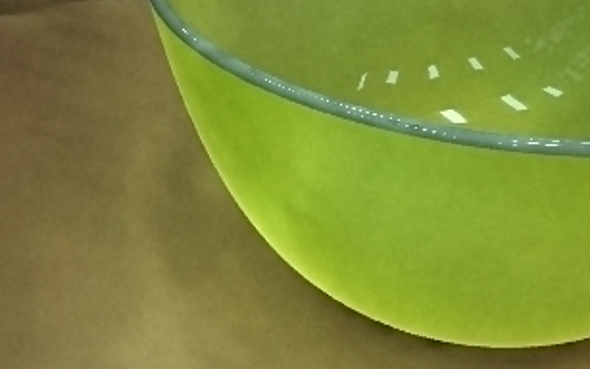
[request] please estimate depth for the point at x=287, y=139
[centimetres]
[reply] Approximately 9.8 centimeters.
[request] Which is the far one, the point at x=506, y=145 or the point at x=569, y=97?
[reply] I think the point at x=569, y=97.
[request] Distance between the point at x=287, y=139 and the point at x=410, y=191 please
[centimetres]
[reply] About 1.7 centimeters, straight-line.
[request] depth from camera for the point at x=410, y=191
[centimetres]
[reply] The depth is 9.3 centimeters.
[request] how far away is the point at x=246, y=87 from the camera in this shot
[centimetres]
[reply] Looks like 9.8 centimeters.
